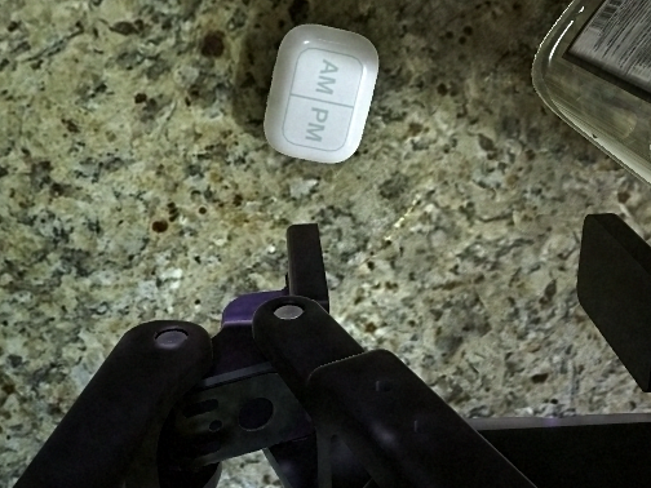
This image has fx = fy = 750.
To grasp the small white case, what opening width is needed?
Answer:
4.5 centimetres
What's the depth to the small white case?
Answer:
32.7 centimetres
